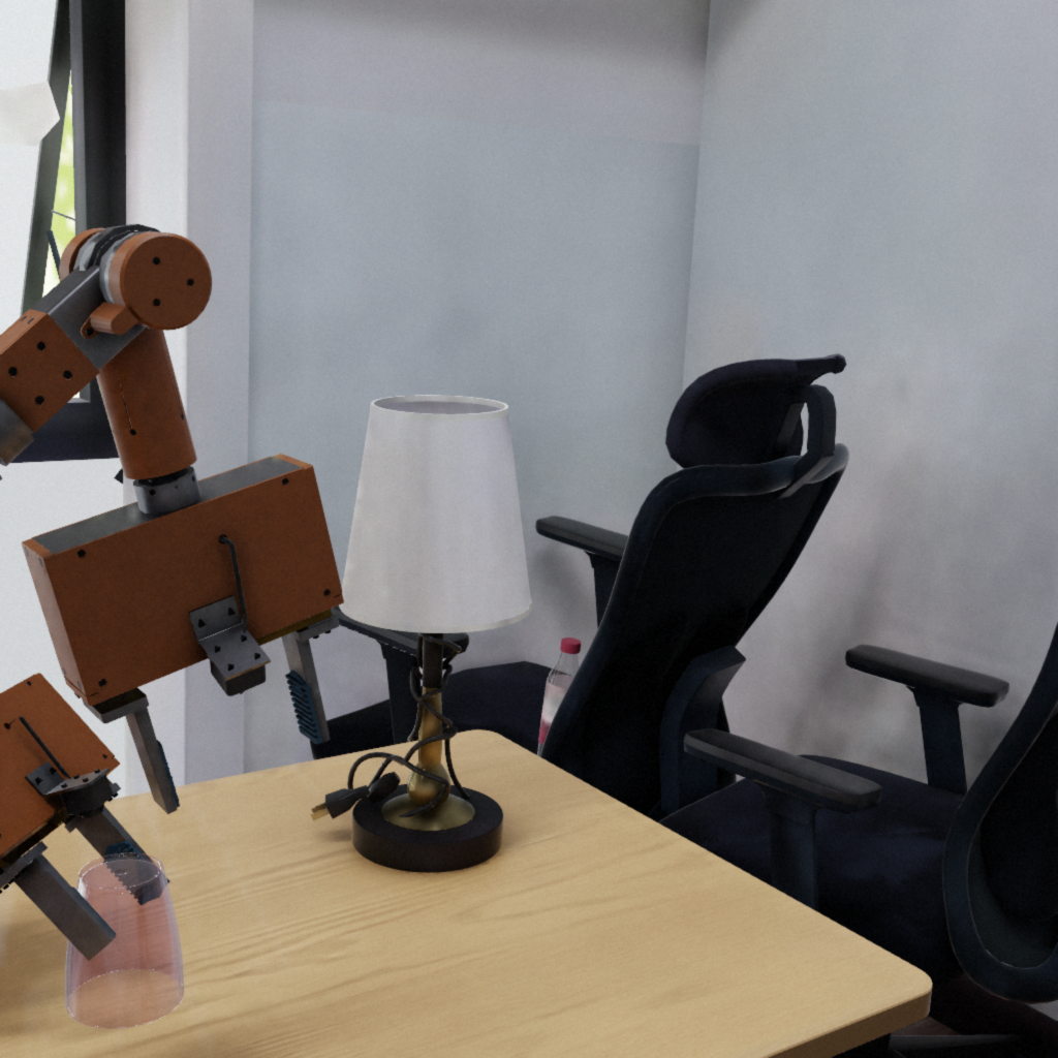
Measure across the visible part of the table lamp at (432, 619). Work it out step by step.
Real size ≈ 39.7 cm
Opposite edges: (401, 869), (461, 395)
Apparent size = √((461 - 401)² + (869 - 395)²) = 478 px
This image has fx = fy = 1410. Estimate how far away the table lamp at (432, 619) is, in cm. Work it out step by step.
Distance = focal length · real size / apparent size = 1410 · 39.7 / 478 = 117.1 cm
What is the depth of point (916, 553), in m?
2.31
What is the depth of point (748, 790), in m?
2.11
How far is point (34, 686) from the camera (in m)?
0.98
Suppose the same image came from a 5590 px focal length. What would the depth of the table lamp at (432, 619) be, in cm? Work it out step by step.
Distance = focal length · real size / apparent size = 5590 · 39.7 / 478 = 464.3 cm
